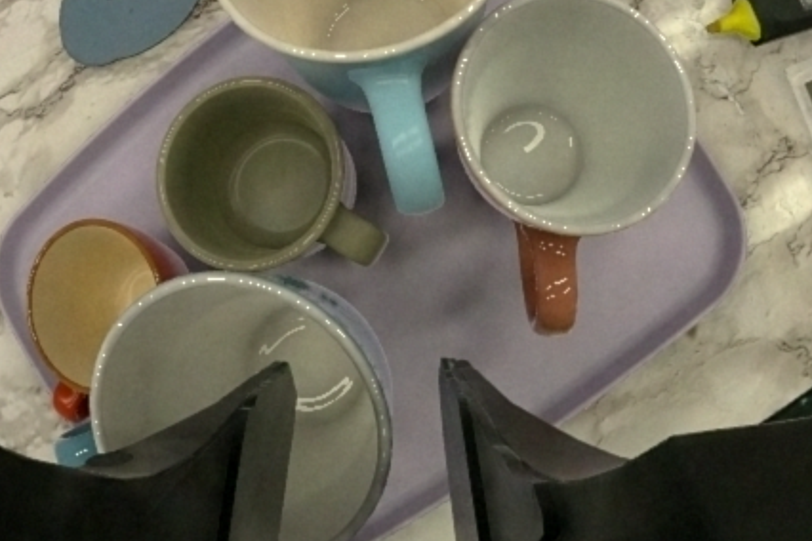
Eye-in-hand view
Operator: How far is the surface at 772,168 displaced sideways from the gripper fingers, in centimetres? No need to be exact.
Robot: For the surface at 772,168: 18 cm to the right.
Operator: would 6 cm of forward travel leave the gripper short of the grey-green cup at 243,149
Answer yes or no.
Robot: Yes
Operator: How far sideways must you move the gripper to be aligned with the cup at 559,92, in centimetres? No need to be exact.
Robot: 7 cm to the right to line up with the cup at 559,92.
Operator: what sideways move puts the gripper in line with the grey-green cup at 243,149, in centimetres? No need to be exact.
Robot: It's 6 cm to the left.
